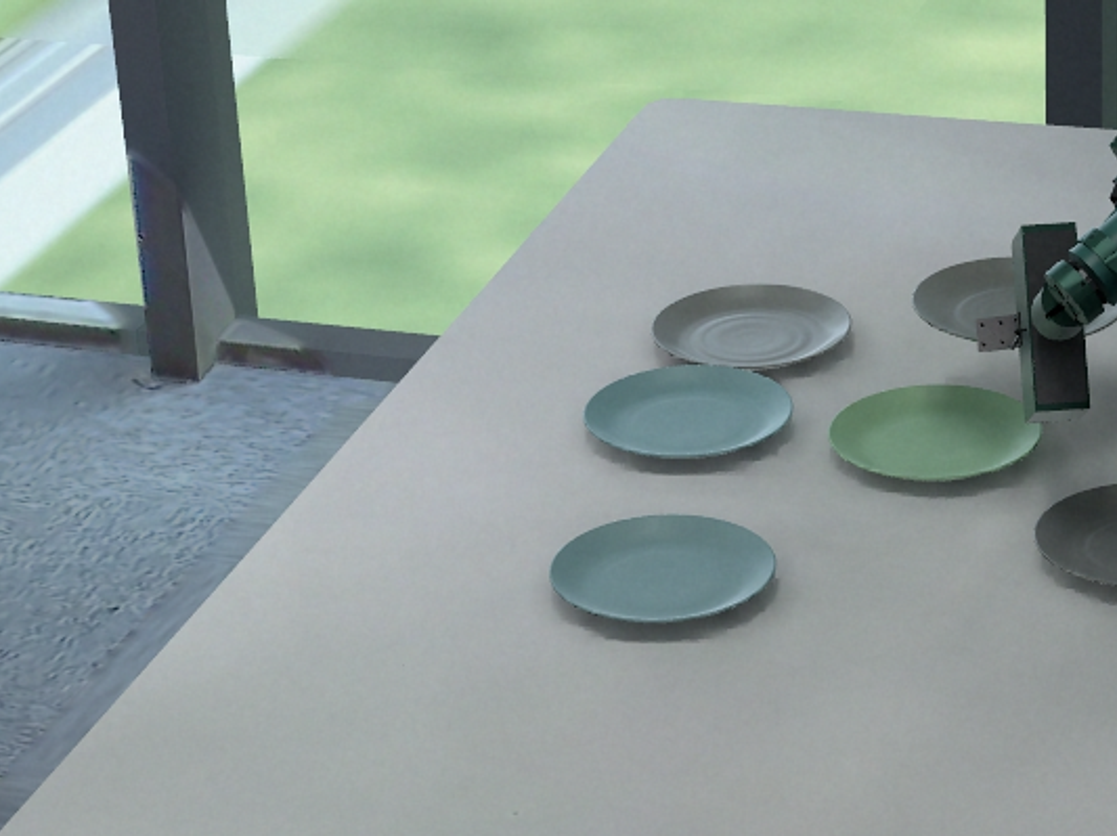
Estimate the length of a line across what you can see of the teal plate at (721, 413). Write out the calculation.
Real size ≈ 18.2 cm
Edges: (582, 411), (791, 411)
Size in pixels = 791 - 582 = 209 px
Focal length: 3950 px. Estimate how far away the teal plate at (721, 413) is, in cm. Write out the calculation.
Distance = focal length * real size / size in pixels = 3950 * 18.2 / 209 = 344.0 cm
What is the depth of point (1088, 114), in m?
4.833
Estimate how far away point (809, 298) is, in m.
3.648
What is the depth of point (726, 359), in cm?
356.0
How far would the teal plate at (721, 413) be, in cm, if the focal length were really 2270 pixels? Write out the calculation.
Distance = focal length * real size / size in pixels = 2270 * 18.2 / 209 = 197.7 cm
